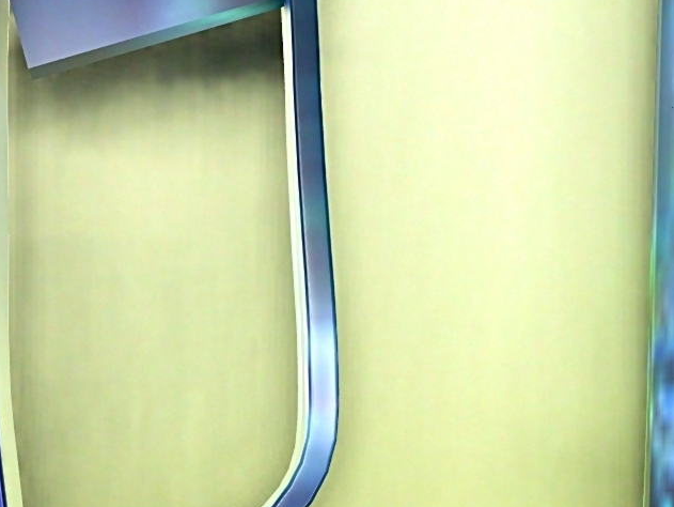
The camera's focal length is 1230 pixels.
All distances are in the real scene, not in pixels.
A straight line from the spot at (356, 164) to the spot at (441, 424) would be 1.8 inches long.
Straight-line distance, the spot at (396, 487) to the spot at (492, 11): 3.3 inches.
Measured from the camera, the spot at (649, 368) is 8.1 inches away.
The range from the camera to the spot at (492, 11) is 8.6 inches.
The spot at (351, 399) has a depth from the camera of 8.0 inches.
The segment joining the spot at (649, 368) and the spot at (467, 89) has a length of 2.2 inches.
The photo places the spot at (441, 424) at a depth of 8.0 inches.
